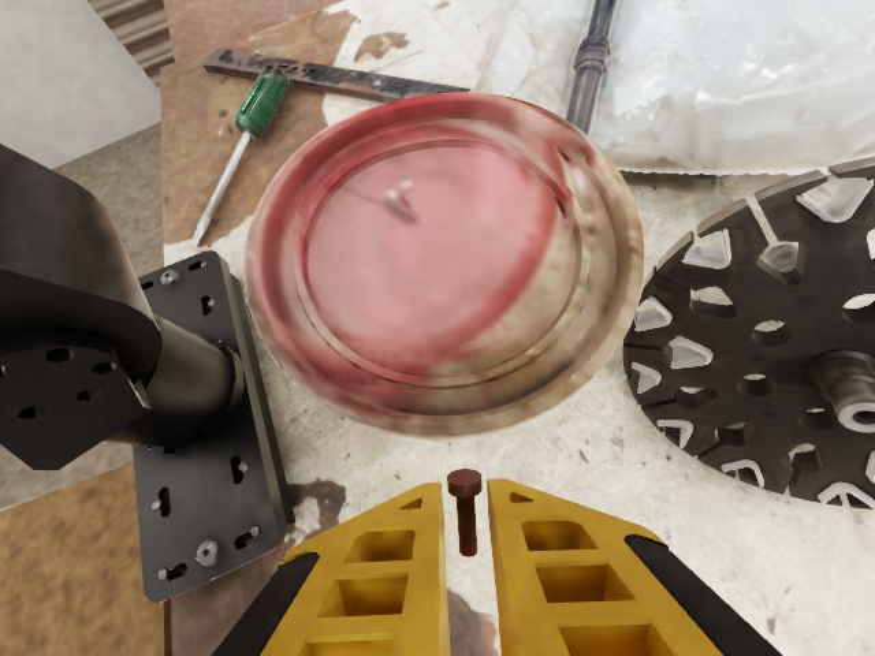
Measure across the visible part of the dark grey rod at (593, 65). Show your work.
Real size ≈ 2.3 cm
Edges: (574, 60), (606, 69)
Apparent size = √((606 − 574)² + (69 − 60)²) = 33 px
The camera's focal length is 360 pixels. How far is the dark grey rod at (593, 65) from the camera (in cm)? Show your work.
Depth = focal length × real size ÷ apparent size = 360 × 2.3 ÷ 33 = 25.1 cm
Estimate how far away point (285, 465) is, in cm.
22.4
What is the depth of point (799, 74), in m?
0.204
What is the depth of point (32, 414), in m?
0.116
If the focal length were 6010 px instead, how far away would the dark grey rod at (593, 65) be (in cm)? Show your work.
Depth = focal length × real size ÷ apparent size = 6010 × 2.3 ÷ 33 = 418.9 cm
